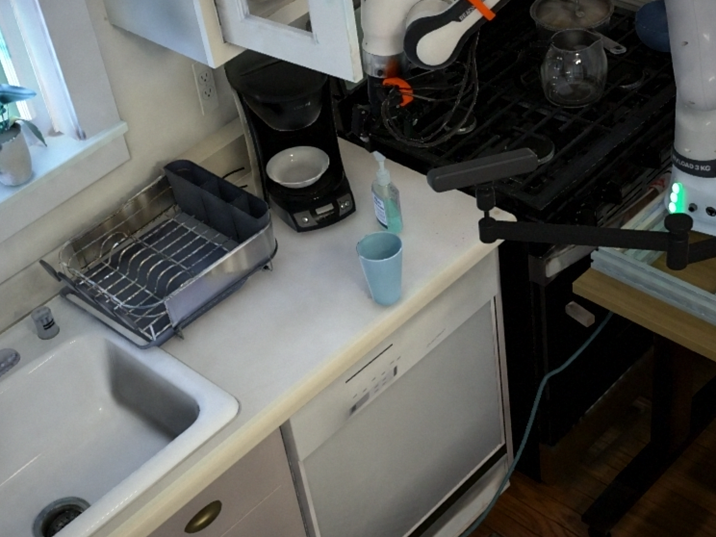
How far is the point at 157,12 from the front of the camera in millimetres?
2288

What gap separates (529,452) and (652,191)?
0.749 metres

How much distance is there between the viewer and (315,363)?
7.580 ft

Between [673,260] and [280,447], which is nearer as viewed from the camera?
[673,260]

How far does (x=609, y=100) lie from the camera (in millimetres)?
2894

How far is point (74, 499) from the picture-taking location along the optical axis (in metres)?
2.385

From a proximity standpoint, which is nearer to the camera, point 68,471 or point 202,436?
point 202,436

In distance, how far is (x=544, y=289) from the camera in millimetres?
2681

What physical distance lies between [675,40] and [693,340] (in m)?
0.552

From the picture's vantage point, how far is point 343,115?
9.356 feet

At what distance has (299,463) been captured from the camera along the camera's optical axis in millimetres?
2389

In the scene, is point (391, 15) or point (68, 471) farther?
point (68, 471)

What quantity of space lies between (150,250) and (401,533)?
33.42 inches

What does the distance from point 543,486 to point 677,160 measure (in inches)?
42.39

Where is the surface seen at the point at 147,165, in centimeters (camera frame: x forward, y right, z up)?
(266.2, -45.2, 22.2)

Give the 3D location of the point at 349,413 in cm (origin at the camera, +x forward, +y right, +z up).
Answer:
(242.9, -1.6, -28.4)

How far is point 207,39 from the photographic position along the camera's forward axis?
221.7cm
